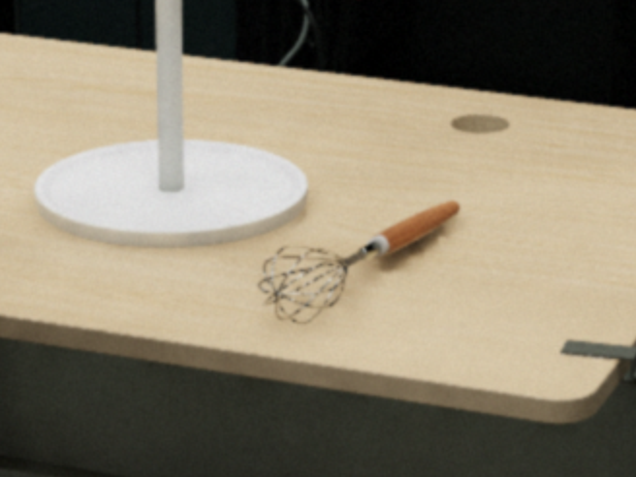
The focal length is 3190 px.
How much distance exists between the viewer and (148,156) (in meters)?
2.515

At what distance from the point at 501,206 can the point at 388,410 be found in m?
0.343

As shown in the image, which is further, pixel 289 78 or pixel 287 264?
pixel 289 78

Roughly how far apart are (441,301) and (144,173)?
32.9 centimetres

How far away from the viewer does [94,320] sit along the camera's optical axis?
2.219 m

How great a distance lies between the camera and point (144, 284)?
2.284m

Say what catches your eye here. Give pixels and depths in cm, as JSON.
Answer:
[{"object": "white stand", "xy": [204, 183], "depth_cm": 245.5}, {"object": "whisk", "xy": [421, 220], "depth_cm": 234.9}]

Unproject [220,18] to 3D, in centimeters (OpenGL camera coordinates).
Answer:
(-11.3, 25.3, -366.1)

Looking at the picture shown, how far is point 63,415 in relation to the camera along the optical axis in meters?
2.848

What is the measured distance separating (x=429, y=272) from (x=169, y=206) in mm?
223

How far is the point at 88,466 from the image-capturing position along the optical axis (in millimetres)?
2856

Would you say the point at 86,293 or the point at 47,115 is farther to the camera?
the point at 47,115

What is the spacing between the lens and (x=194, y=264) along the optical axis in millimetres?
2320

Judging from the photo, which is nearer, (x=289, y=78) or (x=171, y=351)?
(x=171, y=351)

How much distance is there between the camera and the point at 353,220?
2.407 metres

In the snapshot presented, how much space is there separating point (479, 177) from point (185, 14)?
1231 millimetres

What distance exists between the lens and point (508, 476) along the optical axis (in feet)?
8.854

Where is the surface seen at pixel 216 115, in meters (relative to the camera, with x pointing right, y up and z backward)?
(-0.084, 0.102, -2.640)
